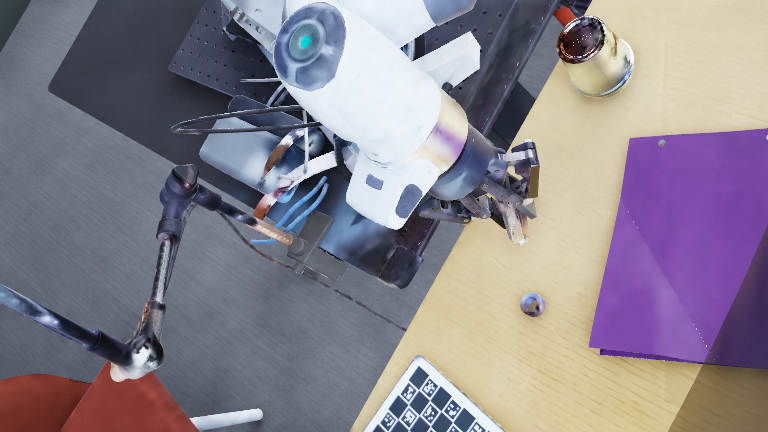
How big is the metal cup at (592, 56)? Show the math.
True size ≈ 9.3 cm
Edge pixels: (564, 28), (623, 88)
Size in pixels = √((623 − 564)² + (88 − 28)²) = 84 px
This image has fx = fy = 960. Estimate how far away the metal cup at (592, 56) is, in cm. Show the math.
Depth = focal length × true size ÷ size in pixels = 960 × 9.3 ÷ 84 = 106.3 cm
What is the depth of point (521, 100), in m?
1.328
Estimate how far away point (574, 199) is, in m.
1.029
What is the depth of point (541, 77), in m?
2.070
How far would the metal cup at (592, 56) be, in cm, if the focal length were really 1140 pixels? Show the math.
Depth = focal length × true size ÷ size in pixels = 1140 × 9.3 ÷ 84 = 126.2 cm
